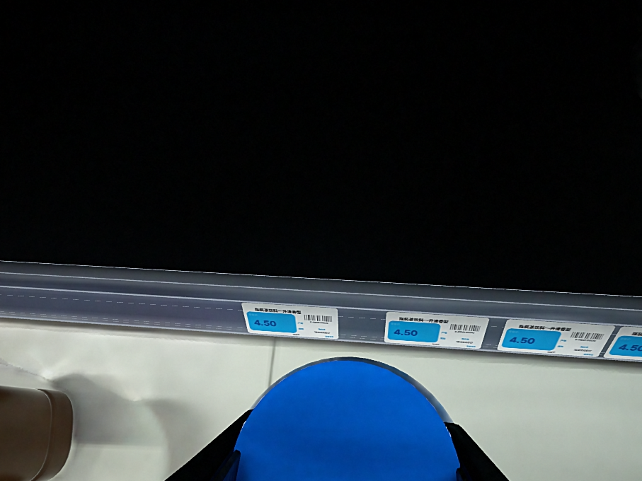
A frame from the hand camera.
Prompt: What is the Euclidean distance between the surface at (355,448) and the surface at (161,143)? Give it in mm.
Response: 427

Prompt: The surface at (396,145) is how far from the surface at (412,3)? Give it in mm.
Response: 190

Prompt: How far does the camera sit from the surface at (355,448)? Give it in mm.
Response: 75

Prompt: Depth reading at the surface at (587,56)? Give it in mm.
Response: 430

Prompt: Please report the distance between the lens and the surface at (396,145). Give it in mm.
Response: 413

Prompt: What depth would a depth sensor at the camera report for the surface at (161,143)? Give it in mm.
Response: 443

